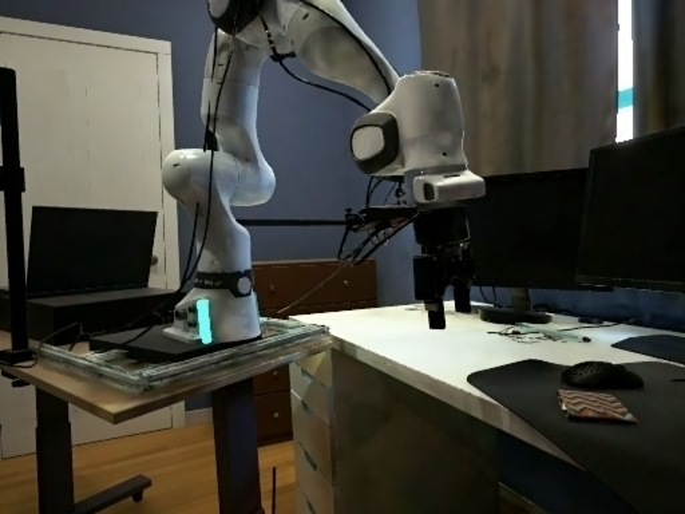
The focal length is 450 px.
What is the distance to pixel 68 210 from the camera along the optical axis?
118.6 cm

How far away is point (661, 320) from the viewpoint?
3.914 ft

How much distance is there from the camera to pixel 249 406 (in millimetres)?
984

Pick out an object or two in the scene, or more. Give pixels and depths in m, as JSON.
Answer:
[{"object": "desk drawer", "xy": [311, 486], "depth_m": 1.415}, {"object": "computer mouse", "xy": [589, 371], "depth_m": 0.726}]

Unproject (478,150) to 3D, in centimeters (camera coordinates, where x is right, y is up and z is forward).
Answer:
(50.6, 39.6, 169.2)

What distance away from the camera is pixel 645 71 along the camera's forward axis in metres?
1.13

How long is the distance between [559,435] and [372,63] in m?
0.60

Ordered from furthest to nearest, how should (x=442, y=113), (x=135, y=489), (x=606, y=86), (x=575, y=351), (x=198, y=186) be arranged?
(x=135, y=489), (x=606, y=86), (x=575, y=351), (x=198, y=186), (x=442, y=113)

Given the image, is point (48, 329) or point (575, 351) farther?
point (48, 329)

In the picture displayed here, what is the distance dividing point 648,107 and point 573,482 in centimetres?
114.2

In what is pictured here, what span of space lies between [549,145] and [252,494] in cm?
128.8

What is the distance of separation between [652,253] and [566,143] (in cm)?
52.6

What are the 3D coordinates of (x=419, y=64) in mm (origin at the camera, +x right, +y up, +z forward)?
(361, 901, 2132)

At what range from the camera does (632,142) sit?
40.65 inches

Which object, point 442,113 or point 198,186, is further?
point 198,186

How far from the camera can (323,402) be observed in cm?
126.7

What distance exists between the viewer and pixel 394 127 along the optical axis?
0.62 metres

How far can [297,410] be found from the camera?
1.51m
